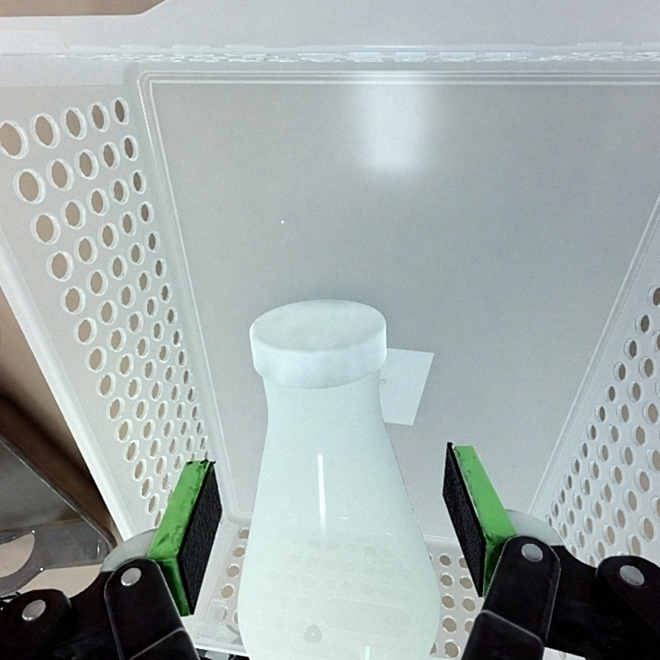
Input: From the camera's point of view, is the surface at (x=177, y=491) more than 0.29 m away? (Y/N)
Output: N
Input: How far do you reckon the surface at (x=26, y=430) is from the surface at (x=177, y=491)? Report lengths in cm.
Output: 19.8 cm
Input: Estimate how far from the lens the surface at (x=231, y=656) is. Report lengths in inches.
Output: 29.5 in
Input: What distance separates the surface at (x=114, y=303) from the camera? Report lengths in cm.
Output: 15.7 cm
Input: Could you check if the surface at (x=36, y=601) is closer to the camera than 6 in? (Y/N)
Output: Y
